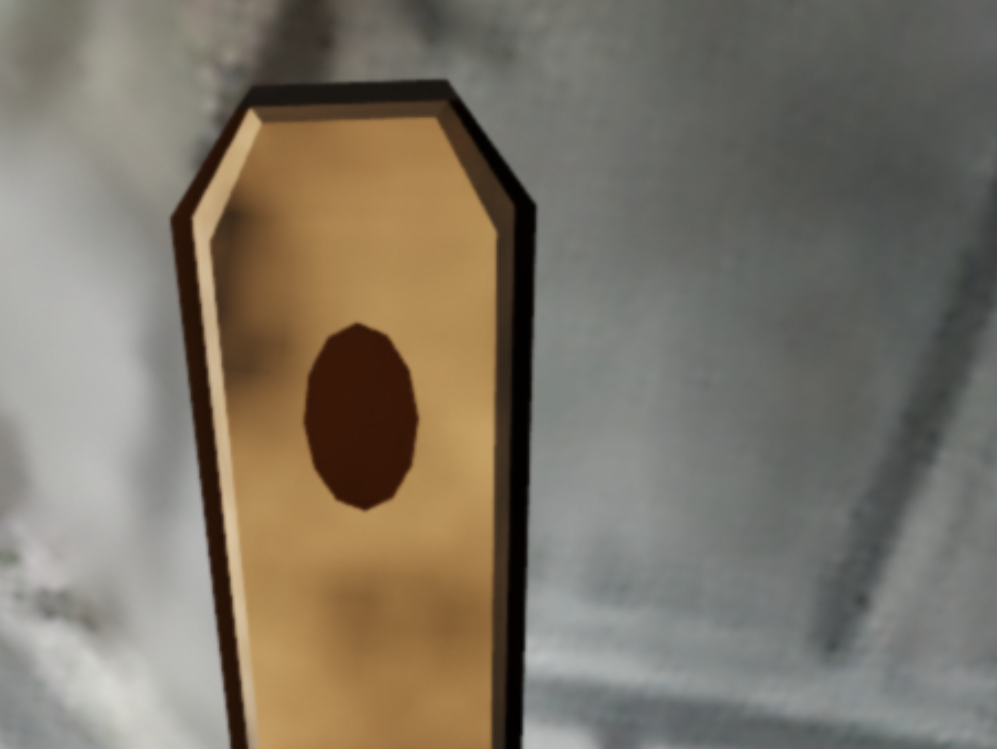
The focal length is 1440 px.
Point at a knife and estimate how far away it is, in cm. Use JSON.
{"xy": [388, 317], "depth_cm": 8.2}
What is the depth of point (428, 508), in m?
0.088
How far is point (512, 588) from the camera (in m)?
0.097
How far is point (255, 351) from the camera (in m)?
0.083
